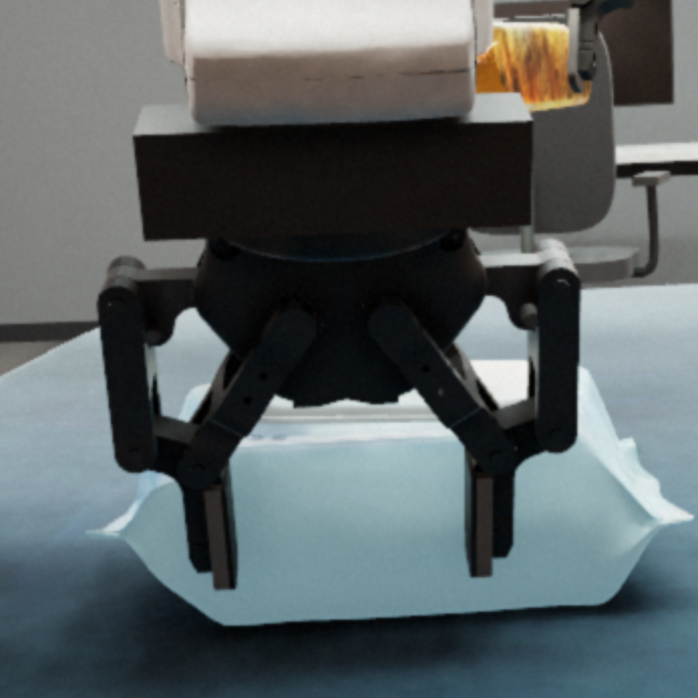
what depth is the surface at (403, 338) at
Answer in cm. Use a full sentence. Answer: Relative to the camera, the surface at (403, 338) sits at a depth of 44 centimetres.
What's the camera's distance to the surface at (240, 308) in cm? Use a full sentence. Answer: The camera sees the surface at (240, 308) at a depth of 44 centimetres.
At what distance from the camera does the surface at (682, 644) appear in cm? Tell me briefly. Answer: The surface at (682, 644) is at a depth of 47 centimetres.
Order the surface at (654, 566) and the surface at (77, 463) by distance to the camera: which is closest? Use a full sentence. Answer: Comparing the surface at (654, 566) and the surface at (77, 463), the smaller distance from the camera belongs to the surface at (654, 566).
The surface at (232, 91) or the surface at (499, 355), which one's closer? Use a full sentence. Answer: Between the surface at (499, 355) and the surface at (232, 91), the one more in the foreground is the surface at (232, 91).
